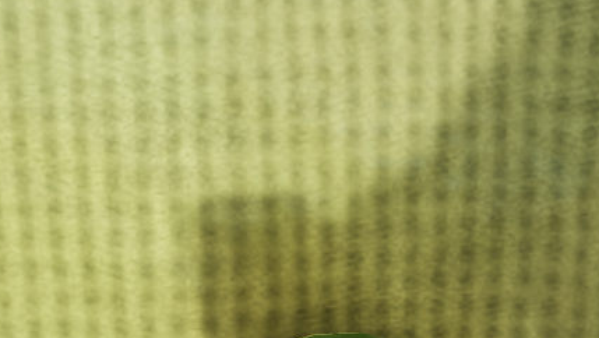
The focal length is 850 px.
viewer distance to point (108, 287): 7.1 in
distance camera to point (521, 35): 6.9 in
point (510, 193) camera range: 7.1 in
